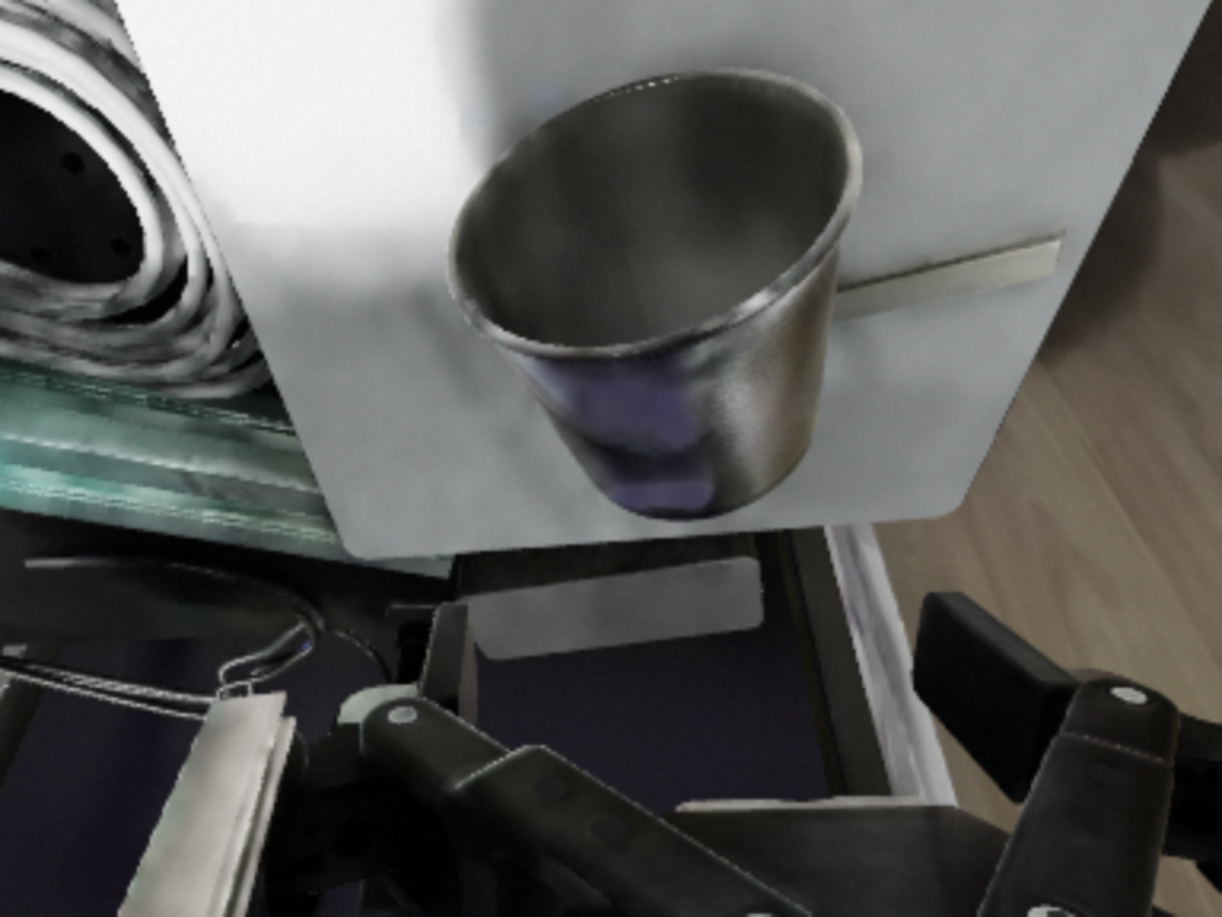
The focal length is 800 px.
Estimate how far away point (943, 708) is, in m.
0.149
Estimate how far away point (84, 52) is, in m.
0.184
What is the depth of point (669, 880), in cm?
7.6
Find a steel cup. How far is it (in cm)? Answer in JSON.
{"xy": [708, 202], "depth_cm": 17.2}
